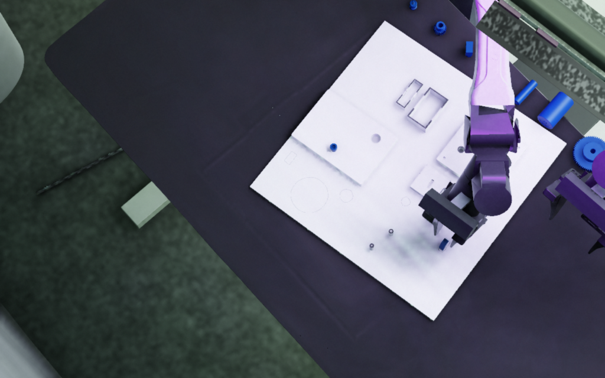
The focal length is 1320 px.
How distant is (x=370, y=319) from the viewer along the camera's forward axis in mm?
2166

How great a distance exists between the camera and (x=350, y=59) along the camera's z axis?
7.573 ft

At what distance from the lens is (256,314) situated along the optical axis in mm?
2963

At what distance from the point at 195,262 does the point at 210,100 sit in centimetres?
78.4

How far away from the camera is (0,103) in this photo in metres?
3.148

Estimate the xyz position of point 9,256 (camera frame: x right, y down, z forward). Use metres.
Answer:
(-0.675, 0.156, 3.031)

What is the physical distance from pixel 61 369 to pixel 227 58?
38.53 inches

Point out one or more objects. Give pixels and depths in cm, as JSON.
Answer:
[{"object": "thin blue rod", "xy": [522, 94], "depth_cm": 225.9}, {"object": "large blue cylinder", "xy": [547, 119], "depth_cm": 222.4}]

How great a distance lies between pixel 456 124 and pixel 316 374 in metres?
0.872

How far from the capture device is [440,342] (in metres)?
2.149

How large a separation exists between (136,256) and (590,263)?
1200 millimetres

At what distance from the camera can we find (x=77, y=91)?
7.588ft

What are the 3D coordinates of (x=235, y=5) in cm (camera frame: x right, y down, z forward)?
(-12.0, -32.8, 235.1)

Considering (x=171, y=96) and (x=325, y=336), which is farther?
(x=171, y=96)

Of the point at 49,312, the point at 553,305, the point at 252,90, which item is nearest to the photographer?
the point at 553,305

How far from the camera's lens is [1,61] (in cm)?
301.5

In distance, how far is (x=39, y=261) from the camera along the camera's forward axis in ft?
9.921

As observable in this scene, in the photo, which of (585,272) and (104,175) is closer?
(585,272)
